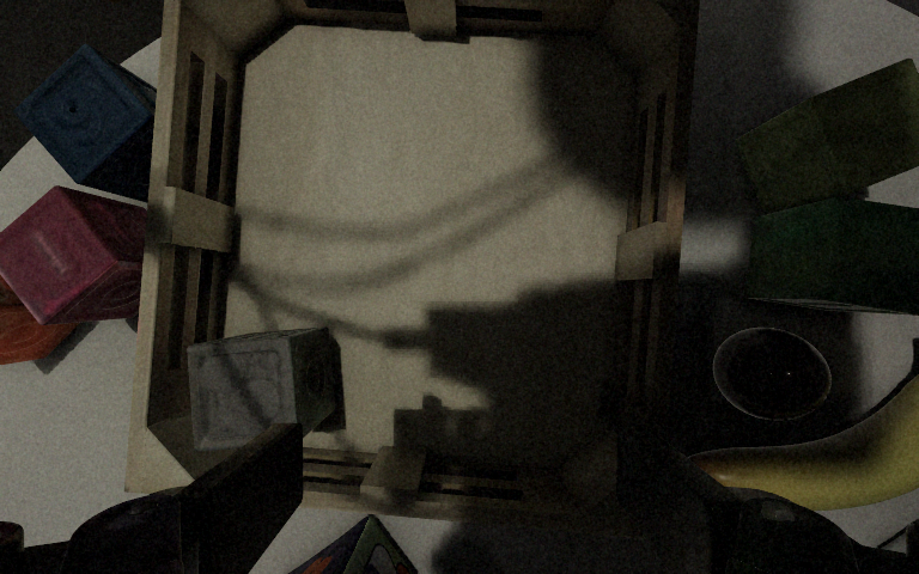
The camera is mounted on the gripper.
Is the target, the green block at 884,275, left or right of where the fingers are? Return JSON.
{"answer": "right"}
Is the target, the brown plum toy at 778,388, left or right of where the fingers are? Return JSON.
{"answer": "right"}
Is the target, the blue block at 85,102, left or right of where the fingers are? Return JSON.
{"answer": "left"}
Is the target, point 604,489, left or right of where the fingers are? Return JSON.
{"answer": "right"}
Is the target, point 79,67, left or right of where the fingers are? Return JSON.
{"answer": "left"}
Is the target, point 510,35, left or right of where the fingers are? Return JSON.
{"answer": "right"}
